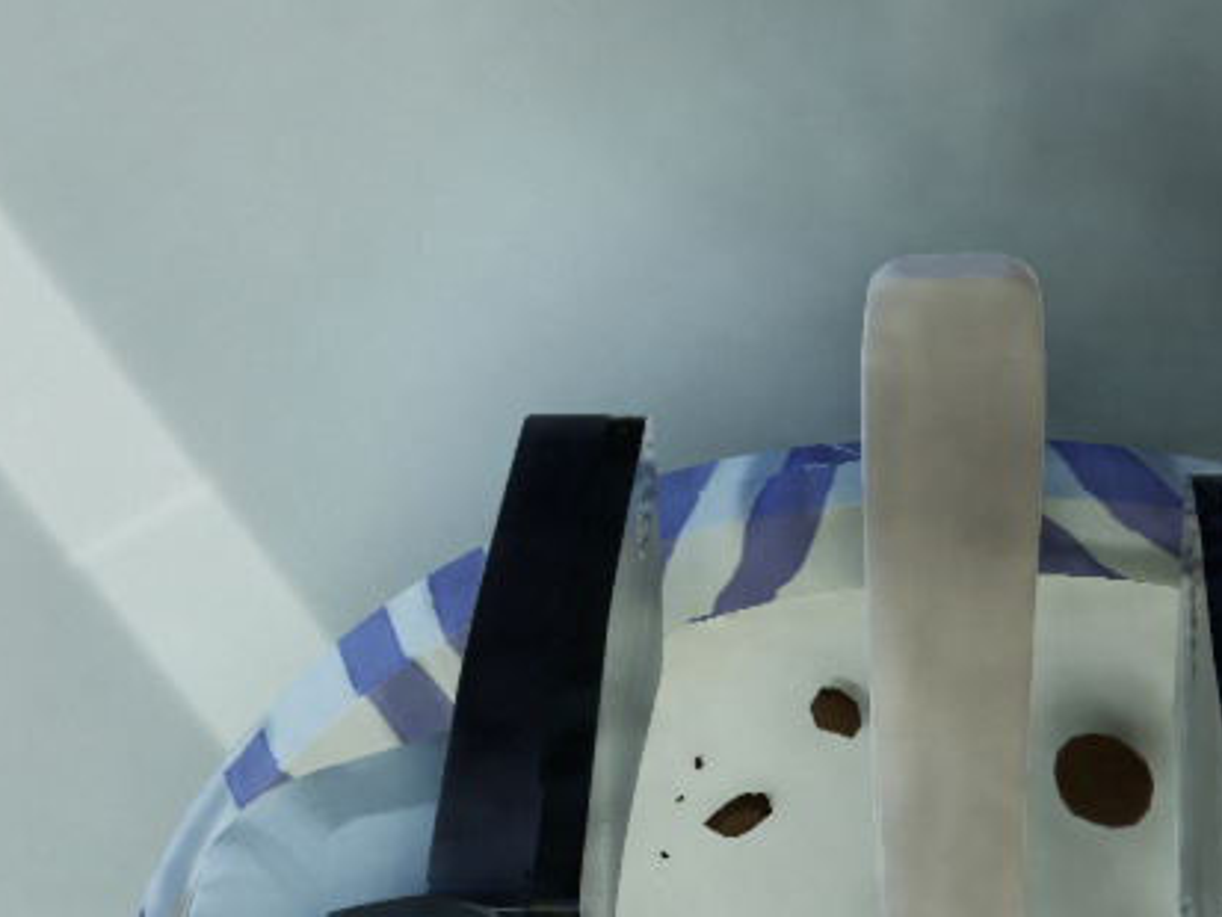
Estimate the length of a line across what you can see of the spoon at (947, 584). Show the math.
Physical size ≈ 1.1 cm
Edges: (866, 584), (1037, 584)
Size in the image = 1037 − 866 = 171 px
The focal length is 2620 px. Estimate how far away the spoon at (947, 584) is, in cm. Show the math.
Depth = focal length × physical size / size in the image = 2620 × 1.1 / 171 = 16.9 cm
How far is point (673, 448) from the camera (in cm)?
21.8
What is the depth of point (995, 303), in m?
0.159
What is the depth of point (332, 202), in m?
0.209
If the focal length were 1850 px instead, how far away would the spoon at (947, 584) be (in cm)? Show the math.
Depth = focal length × physical size / size in the image = 1850 × 1.1 / 171 = 11.9 cm
